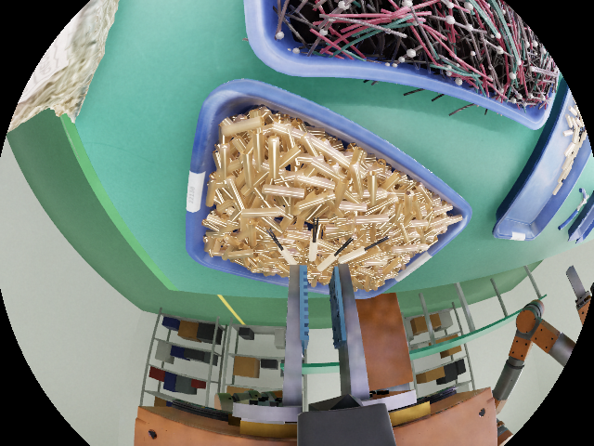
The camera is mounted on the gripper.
the depth at the shiny sleeve at 370,217 in millimeters? Number only.
Answer: 128
the cream cylindrical component at 312,252 further than 90 millimetres from cam
Answer: yep
Tell me which of point 366,393 and the blue tray at 530,195 sits nearer to the lens.
Answer: point 366,393
Is point 390,371 nearer to the camera than point 382,79, or the other way round?
Answer: point 382,79
How far from the camera would you say point 345,194 is in millimeters? Number only.
Answer: 119
What's nearer the camera in this picture, point 432,180 or point 258,229?
Answer: point 432,180
